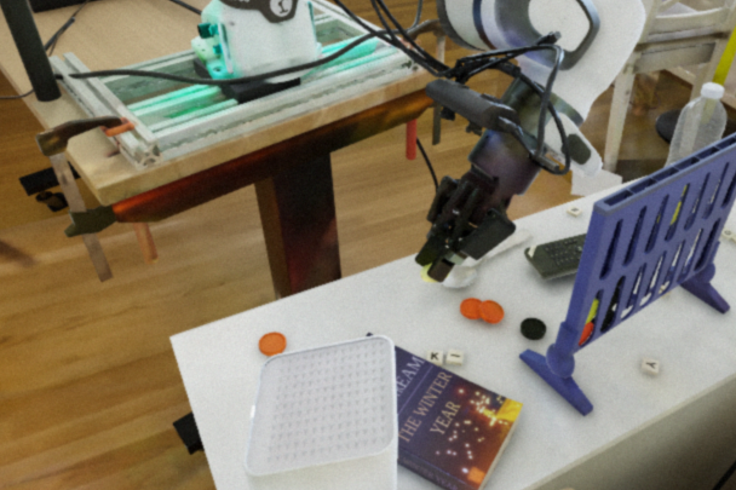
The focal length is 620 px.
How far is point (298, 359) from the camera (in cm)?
46.9
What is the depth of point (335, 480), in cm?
40.6
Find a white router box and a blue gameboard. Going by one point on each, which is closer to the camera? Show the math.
White router box: at (338, 408), depth ~ 42.8 cm
Blue gameboard: at (631, 209), depth ~ 57.0 cm
Depths: 42.8 < 57.0
Closer to the camera: white router box
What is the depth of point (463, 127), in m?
2.390
